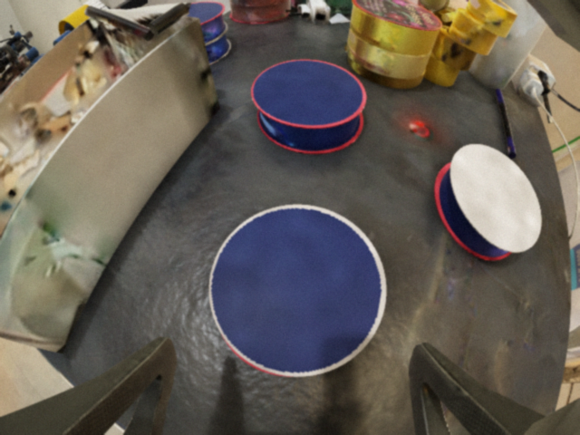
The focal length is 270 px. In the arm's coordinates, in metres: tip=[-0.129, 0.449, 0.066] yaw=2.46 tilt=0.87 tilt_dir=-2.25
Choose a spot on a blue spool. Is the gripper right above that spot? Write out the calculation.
Blue spool: pixel (278, 262)
Going straight down, the gripper lands at: (292, 354)
Offset right in the image ≈ -0.010 m
Offset up in the image ≈ 0.050 m
Image right, in the arm's axes = (cos(yaw), sin(yaw)) = (cos(2.46), sin(2.46)) = (-0.777, 0.630)
Image up, in the arm's axes = (-sin(yaw), cos(yaw)) = (-0.630, -0.777)
Move = offset right · image right + offset up · image up = -0.010 · (-0.777, 0.630) + 0.050 · (-0.630, -0.777) = (-0.024, -0.045) m
Goal = tip + move = (-0.129, 0.449) + (-0.024, -0.045) = (-0.153, 0.404) m
Length of the move = √((-0.024)² + (-0.045)²) = 0.051 m
Lined up (within 0.02 m)? 0.051 ≥ 0.02, so no
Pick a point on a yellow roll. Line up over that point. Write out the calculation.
Yellow roll: pixel (471, 33)
Going straight down, the gripper lands at: (292, 354)
Offset right in the image ≈ 0.176 m
Offset up in the image ≈ 0.267 m
Image right, in the arm's axes = (cos(yaw), sin(yaw)) = (cos(2.46), sin(2.46)) = (-0.777, 0.630)
Image up, in the arm's axes = (-sin(yaw), cos(yaw)) = (-0.630, -0.777)
Move = offset right · image right + offset up · image up = 0.176 · (-0.777, 0.630) + 0.267 · (-0.630, -0.777) = (-0.305, -0.097) m
Goal = tip + move = (-0.129, 0.449) + (-0.305, -0.097) = (-0.434, 0.352) m
Length of the move = √((-0.305)² + (-0.097)²) = 0.320 m
Already lined up (within 0.02 m)? 0.320 ≥ 0.02, so no
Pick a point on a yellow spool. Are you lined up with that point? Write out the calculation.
Yellow spool: pixel (388, 33)
Going straight down, the gripper lands at: (292, 354)
Offset right in the image ≈ 0.080 m
Offset up in the image ≈ 0.253 m
Image right, in the arm's axes = (cos(yaw), sin(yaw)) = (cos(2.46), sin(2.46)) = (-0.777, 0.630)
Image up, in the arm's axes = (-sin(yaw), cos(yaw)) = (-0.630, -0.777)
Move = offset right · image right + offset up · image up = 0.080 · (-0.777, 0.630) + 0.253 · (-0.630, -0.777) = (-0.222, -0.146) m
Goal = tip + move = (-0.129, 0.449) + (-0.222, -0.146) = (-0.351, 0.303) m
Length of the move = √((-0.222)² + (-0.146)²) = 0.266 m
Lined up (within 0.02 m)? 0.266 ≥ 0.02, so no
